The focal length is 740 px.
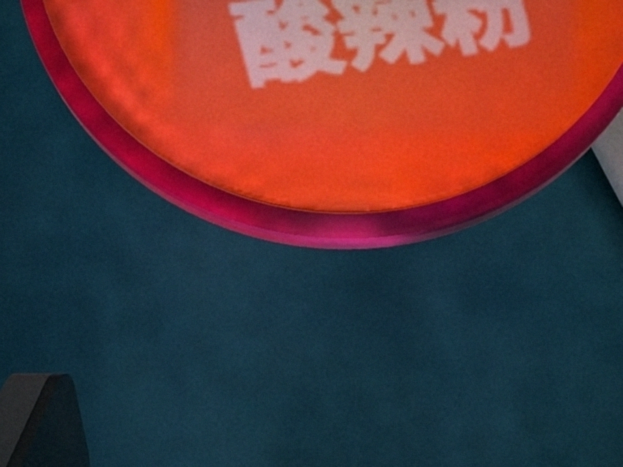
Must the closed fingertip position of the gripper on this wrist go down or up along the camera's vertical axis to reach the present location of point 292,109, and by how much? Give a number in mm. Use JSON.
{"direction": "up", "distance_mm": 44}

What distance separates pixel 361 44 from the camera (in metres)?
0.127

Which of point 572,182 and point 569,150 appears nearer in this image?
point 569,150

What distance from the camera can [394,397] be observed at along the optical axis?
234mm

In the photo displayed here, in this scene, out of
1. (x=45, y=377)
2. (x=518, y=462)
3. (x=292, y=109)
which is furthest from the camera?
(x=518, y=462)

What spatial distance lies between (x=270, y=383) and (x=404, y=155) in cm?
13.0

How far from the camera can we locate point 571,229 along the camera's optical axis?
0.244 m

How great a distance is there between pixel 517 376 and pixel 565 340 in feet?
0.065

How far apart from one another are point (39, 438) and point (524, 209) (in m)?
0.192

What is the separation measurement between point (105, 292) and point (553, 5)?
0.167 metres

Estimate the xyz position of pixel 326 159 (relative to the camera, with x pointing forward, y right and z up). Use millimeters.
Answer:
(124, 3, 12)

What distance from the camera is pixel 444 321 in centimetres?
23.8

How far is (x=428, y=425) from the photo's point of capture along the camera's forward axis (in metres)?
0.233

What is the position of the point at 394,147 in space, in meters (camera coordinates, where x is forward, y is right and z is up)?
(0.124, 0.014, 0.014)

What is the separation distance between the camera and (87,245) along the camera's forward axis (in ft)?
0.798

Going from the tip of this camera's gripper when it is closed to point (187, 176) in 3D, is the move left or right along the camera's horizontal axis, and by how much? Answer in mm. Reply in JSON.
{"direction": "left", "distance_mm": 31}

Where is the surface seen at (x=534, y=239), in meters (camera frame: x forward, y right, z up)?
(0.243, 0.074, -0.002)

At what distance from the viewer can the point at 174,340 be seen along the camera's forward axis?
0.779 ft

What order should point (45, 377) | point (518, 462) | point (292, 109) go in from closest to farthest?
point (45, 377) → point (292, 109) → point (518, 462)

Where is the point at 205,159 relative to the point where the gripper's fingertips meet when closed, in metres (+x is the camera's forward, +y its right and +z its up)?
(0.017, -0.028, 0.036)

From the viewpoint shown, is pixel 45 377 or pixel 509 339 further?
pixel 509 339

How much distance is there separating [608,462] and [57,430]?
0.192m

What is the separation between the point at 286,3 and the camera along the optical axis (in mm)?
129

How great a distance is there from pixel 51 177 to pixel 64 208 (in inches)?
0.46

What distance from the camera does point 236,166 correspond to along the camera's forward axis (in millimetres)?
123

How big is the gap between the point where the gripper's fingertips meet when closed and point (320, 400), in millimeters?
132
